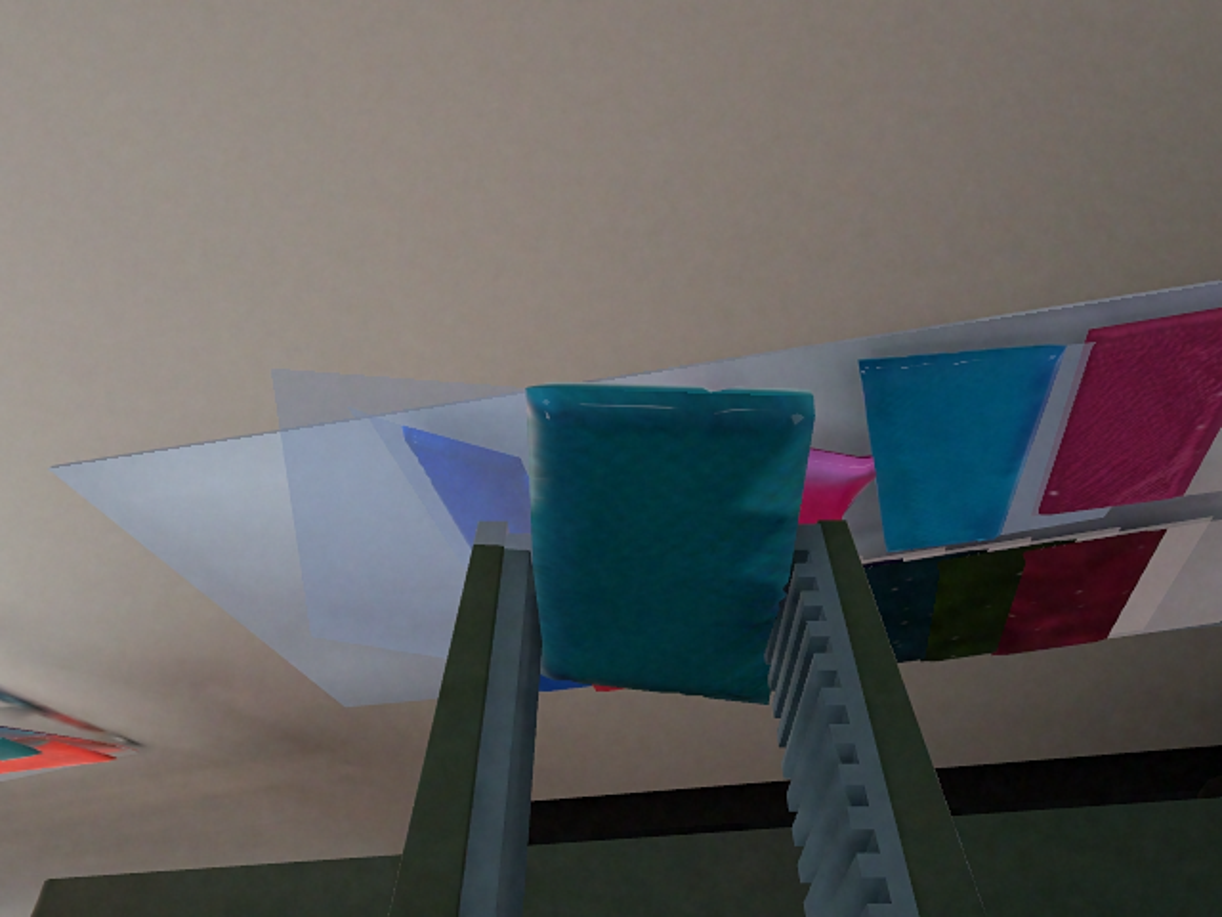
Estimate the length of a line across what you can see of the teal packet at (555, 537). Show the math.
Real size ≈ 5.7 cm
Opposite edges: (294, 528), (794, 546)
Size in pixels = √((794 − 294)² + (546 − 528)²) = 500 px
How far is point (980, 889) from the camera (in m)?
0.201
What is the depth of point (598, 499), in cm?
8.4
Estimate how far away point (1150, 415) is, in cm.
16.6
